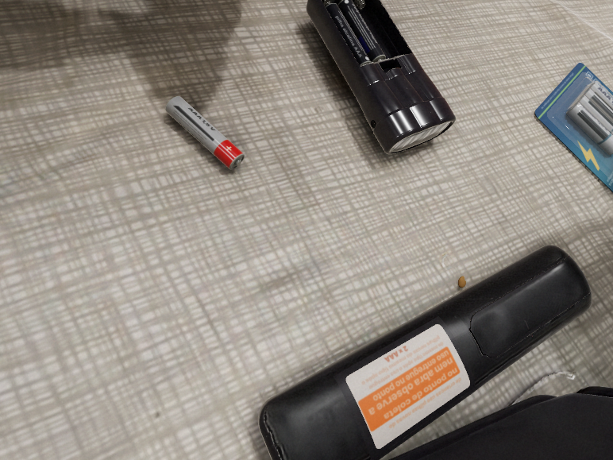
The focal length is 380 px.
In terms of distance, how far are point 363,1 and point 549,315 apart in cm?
20.8

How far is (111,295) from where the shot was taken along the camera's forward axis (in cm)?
16.9

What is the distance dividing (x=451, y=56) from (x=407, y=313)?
184 millimetres

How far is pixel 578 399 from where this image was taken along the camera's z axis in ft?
0.558

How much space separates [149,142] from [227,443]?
0.141 metres

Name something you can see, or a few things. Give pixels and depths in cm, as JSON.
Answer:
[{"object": "black flashlight", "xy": [415, 100], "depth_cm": 20.3}, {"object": "black remote", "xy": [322, 418], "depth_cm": 15.1}]

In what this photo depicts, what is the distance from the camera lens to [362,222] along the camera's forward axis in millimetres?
203

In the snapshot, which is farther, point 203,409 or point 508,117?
point 508,117

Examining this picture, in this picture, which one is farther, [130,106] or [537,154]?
[537,154]

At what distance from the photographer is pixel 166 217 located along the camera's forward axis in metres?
0.184

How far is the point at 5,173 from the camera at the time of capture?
176 mm

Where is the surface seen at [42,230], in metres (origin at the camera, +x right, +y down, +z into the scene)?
(-0.110, 0.000, 0.172)

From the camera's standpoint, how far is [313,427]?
15.0 centimetres

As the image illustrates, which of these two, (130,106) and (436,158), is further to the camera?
(436,158)

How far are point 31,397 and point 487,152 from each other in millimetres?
260

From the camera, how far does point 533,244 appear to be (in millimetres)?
222

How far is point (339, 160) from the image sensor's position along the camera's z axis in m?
0.212

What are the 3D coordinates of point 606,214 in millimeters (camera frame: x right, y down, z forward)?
(204, -10, 242)
